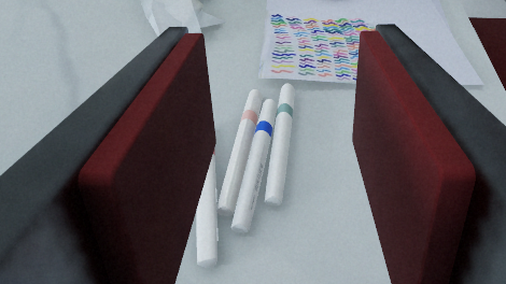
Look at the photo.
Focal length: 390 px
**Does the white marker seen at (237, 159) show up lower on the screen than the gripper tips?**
Yes.

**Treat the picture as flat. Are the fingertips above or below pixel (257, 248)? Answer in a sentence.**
In the picture, the fingertips are above pixel (257, 248).

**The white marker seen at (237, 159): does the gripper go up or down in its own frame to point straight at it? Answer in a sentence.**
Shift down.

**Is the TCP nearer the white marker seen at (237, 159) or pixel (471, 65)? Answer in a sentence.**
It would be the white marker seen at (237, 159).

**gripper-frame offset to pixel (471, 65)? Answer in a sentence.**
It's 18.9 centimeters right, 11.6 centimeters down and 30.7 centimeters forward.

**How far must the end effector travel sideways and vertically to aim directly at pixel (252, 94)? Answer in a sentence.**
That's 3.0 centimeters left and 12.1 centimeters down.

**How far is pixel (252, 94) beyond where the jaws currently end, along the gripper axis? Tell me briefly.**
24.9 centimeters forward.

